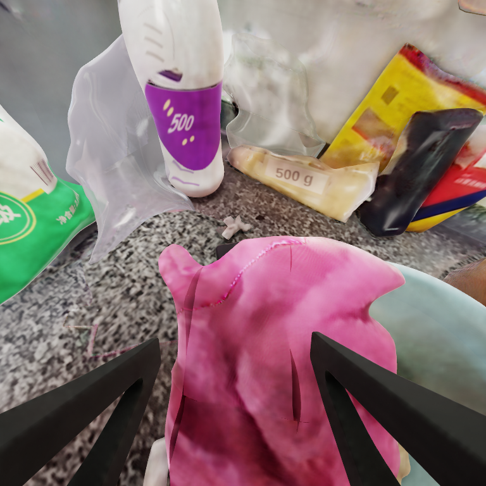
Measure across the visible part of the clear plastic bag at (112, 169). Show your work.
Real span ~ 20.2 cm
Opposite edges: (75, 78), (136, 227)
Span in the image = sqrt((136 - 75)**2 + (227 - 78)**2) = 161 px
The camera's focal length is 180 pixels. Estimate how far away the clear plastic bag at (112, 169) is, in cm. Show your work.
Depth = focal length * real span / span in the image = 180 * 20.2 / 161 = 22.6 cm
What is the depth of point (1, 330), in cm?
19.8
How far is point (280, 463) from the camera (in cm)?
8.3
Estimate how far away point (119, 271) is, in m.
0.244
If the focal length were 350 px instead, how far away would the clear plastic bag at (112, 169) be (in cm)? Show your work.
Depth = focal length * real span / span in the image = 350 * 20.2 / 161 = 43.9 cm
